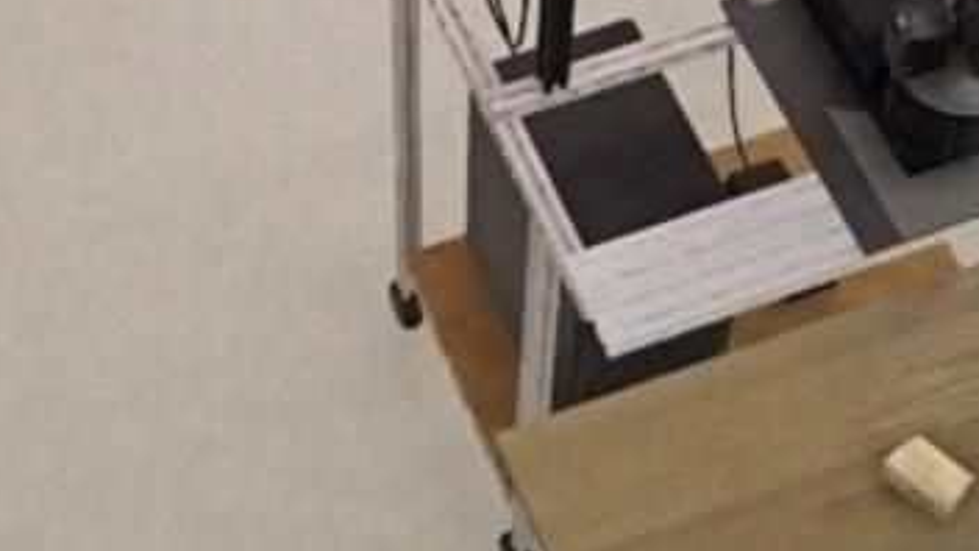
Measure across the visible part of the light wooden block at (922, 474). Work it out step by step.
True size: about 5.3 cm
Endpoints: (893, 451), (959, 502)
Size in the image = sqrt((959 - 893)^2 + (502 - 451)^2) = 83 px
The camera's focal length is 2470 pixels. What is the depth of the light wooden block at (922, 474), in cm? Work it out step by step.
Distance from the camera = focal length * true size / size in the image = 2470 * 5.3 / 83 = 157.7 cm
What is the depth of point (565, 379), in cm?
218.3
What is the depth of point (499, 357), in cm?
235.0
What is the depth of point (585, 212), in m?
2.092
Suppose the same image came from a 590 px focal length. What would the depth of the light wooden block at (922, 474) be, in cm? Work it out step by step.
Distance from the camera = focal length * true size / size in the image = 590 * 5.3 / 83 = 37.7 cm
